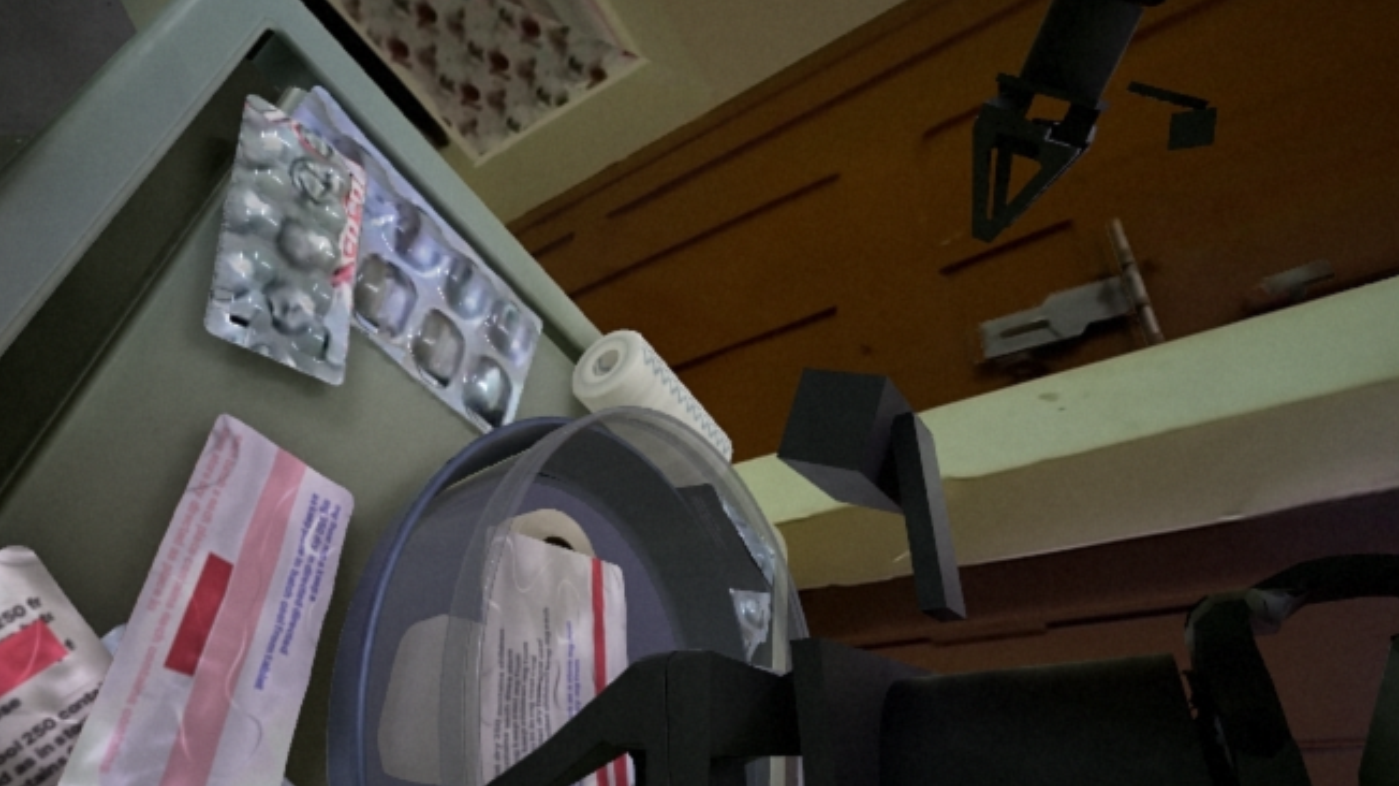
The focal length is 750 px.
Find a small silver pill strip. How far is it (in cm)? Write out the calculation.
Position in the image: (318, 196)
Edges: (221, 226), (358, 251)
Size in pixels = √((358 - 221)² + (251 - 226)²) = 139 px
True size ≈ 3.9 cm
Depth = focal length · true size / size in pixels = 750 · 3.9 / 139 = 21.0 cm
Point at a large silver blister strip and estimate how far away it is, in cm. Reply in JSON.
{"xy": [400, 252], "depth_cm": 24.7}
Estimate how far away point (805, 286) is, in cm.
91.2
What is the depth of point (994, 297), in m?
0.738
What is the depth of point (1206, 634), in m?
0.132
